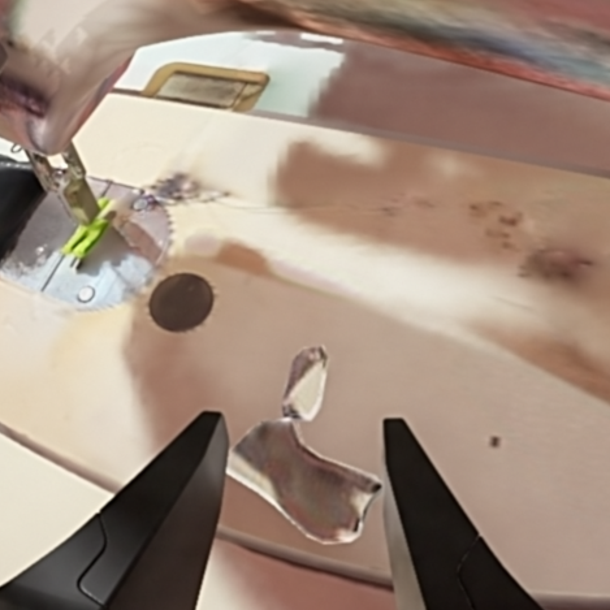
> point x=55, y=141 further from lens than point x=168, y=471
Return a boolean.
true
> What distance is point x=199, y=13 from the camera at?
Point x=199, y=13 sits about 8 cm away.
> Depth of point x=354, y=30 from the viewer?
It's roughly 8 cm from the lens.
> camera to point x=5, y=239 distance pls
Depth: 22 cm.
> In the actual world, point x=410, y=481 is how far from point x=168, y=471?
They're about 4 cm apart.
> Give me the depth of point x=410, y=481.
Point x=410, y=481 sits about 9 cm away.
> What's the camera's distance to point x=163, y=202?
Its depth is about 23 cm.
